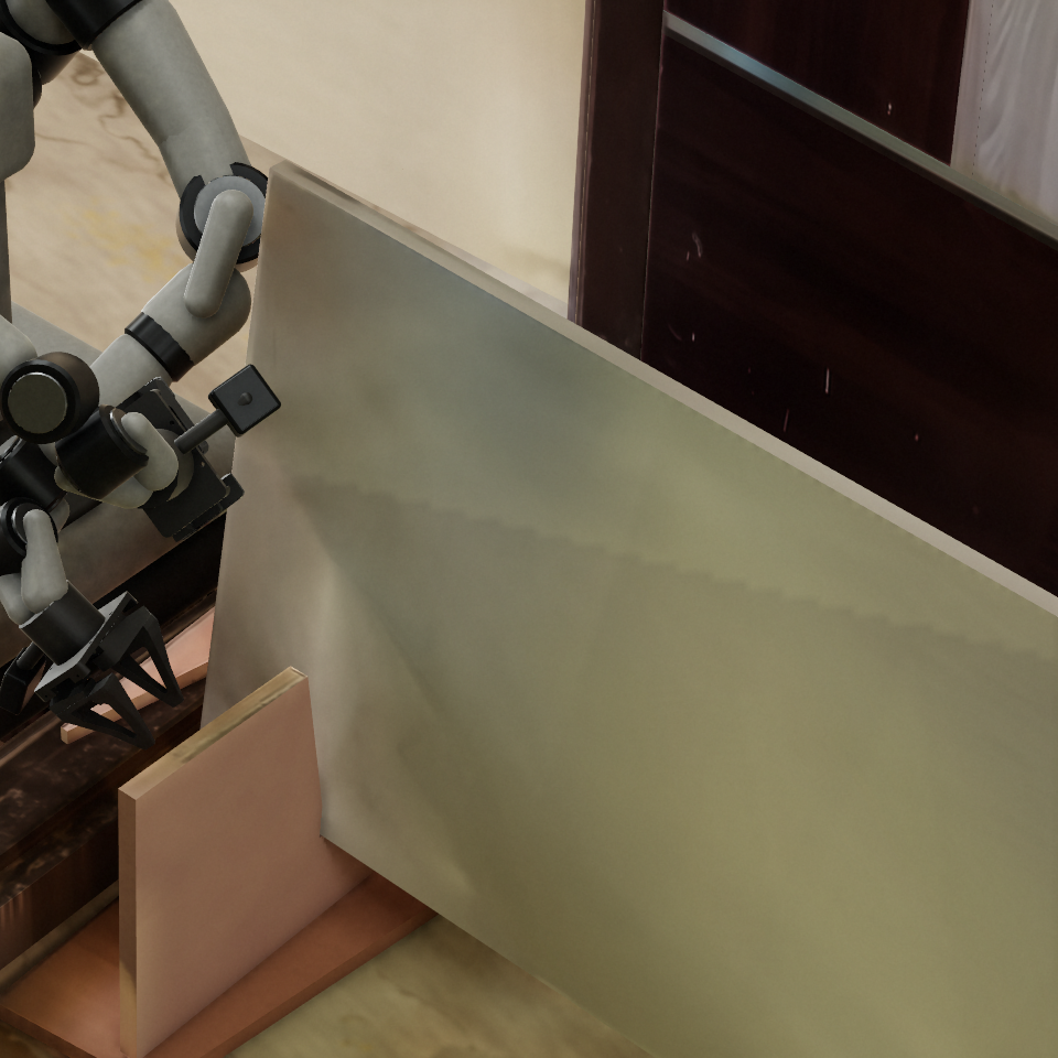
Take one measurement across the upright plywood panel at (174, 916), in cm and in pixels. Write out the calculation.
Real size ≈ 31.1 cm
Edges: (12, 1025), (320, 819)
Size in the image = √((320 - 12)² + (1025 - 819)²) = 371 px
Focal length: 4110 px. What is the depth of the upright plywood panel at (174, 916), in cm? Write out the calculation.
Distance = focal length × real size / size in the image = 4110 × 31.1 / 371 = 344.5 cm
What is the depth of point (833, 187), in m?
3.630
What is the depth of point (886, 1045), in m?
3.132
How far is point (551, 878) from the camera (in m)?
3.309
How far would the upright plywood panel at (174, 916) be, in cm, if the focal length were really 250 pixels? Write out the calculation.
Distance = focal length × real size / size in the image = 250 × 31.1 / 371 = 21.0 cm
